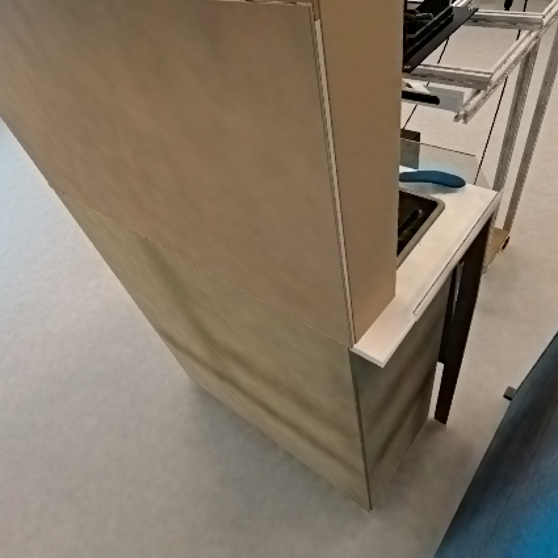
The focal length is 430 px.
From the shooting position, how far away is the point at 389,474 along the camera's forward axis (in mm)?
914

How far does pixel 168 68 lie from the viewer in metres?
0.30

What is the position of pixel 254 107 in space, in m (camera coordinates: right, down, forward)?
(-0.015, -0.108, 0.271)

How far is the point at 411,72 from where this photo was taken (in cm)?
67.5

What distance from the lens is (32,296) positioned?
1.61 m

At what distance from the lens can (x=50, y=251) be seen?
1.77 m

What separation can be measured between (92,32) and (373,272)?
0.29 metres

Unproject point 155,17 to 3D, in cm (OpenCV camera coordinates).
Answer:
(-7.7, -16.4, 27.4)

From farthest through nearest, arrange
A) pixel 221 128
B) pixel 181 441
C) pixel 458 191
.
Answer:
pixel 181 441
pixel 458 191
pixel 221 128

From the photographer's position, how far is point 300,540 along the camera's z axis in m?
0.91

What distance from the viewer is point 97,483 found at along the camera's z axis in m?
1.08

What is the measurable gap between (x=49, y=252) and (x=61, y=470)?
37.58 inches

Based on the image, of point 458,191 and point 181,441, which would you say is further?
point 181,441

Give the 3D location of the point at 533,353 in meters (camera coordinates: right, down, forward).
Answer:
(0.656, 0.193, 1.083)

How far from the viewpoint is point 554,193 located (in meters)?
1.44

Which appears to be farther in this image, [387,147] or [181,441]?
[181,441]

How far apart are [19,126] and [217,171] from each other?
0.44 metres

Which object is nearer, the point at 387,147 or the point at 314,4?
the point at 314,4

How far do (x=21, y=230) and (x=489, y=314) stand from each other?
189.5cm

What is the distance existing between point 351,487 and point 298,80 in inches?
32.89

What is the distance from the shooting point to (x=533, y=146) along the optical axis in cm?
104.6

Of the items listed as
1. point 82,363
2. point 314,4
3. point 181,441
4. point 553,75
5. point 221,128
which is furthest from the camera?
point 82,363

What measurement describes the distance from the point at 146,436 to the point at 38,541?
0.32m
